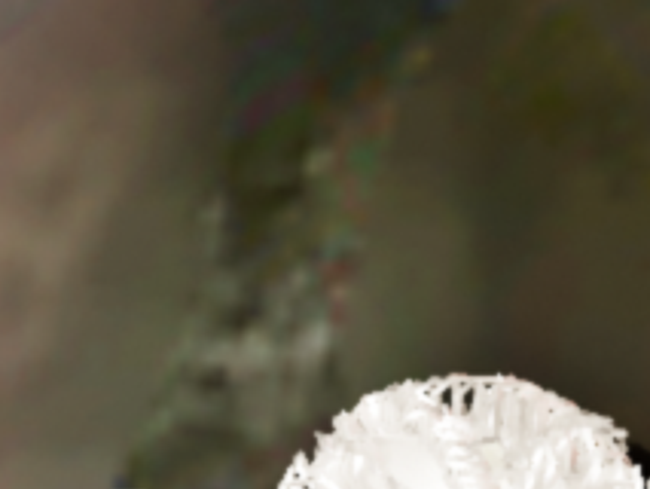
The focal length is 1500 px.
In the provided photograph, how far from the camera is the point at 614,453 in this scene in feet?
0.463

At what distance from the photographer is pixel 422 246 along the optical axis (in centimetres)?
17.6

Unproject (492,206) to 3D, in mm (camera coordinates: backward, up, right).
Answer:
(-171, 4, 19)

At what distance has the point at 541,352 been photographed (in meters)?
0.164

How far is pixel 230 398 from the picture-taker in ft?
0.627

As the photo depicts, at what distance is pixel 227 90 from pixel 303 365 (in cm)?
3.9

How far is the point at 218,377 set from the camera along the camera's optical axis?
193mm

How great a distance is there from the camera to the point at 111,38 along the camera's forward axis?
21.5 cm

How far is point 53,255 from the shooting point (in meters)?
0.216

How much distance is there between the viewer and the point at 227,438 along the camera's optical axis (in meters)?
0.190

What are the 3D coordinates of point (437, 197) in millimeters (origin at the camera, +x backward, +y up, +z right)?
(-176, 6, 13)

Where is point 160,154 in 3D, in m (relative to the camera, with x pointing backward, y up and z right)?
(-0.206, 0.012, -0.022)

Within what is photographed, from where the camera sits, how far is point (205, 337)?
0.641ft

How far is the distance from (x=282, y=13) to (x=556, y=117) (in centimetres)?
4.6
